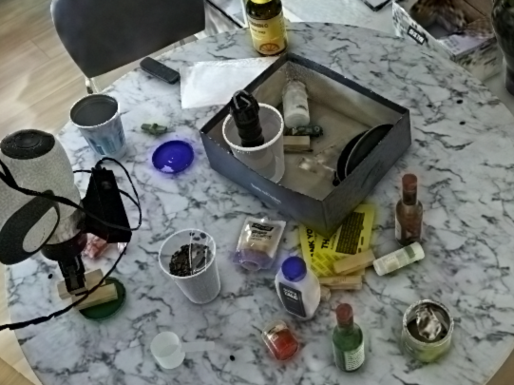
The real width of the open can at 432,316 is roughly 0.08 m.
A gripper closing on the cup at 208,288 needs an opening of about 0.09 m.
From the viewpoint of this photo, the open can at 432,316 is 1.14 m away.
